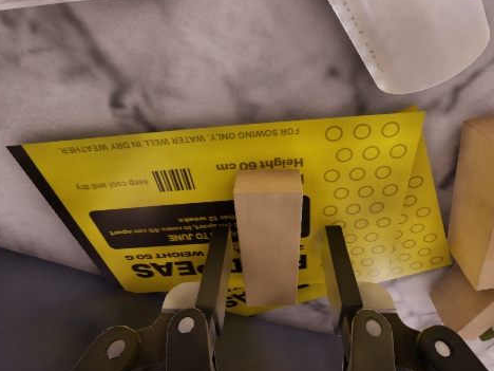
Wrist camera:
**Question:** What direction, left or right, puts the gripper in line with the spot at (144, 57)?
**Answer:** Left, judging by the image.

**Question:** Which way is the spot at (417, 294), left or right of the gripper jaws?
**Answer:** Pretty sure it's right.

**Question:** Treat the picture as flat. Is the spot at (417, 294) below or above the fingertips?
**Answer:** The spot at (417, 294) appears below the fingertips in the picture.

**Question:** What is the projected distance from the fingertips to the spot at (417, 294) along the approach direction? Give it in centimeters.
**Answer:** 0.8 centimeters.

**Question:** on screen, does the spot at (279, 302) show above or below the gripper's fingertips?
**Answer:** The spot at (279, 302) appears below the gripper's fingertips in the photo.

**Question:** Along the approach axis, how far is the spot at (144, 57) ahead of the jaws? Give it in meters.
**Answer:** Roughly 0.005 meters.

